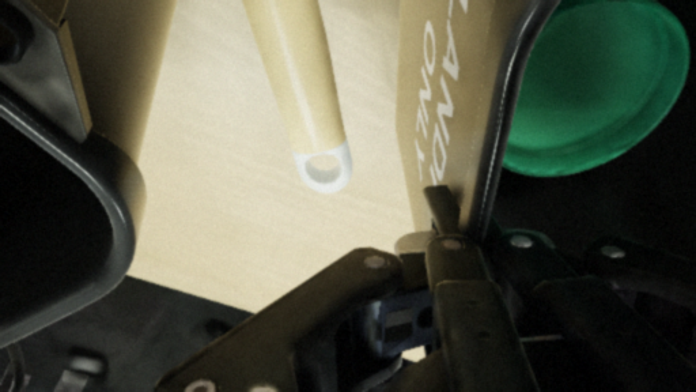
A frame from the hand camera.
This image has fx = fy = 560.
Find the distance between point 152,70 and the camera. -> The camera sees point 152,70 at a depth of 173 mm.
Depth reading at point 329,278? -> Point 329,278 is at a depth of 113 mm.
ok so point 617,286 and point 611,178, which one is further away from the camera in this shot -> Of point 617,286 and point 611,178, the one farther from the camera is point 611,178.
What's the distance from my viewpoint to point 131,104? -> From where the picture was taken, point 131,104 is about 148 mm away.
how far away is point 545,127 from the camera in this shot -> Point 545,127 is at a depth of 238 mm.
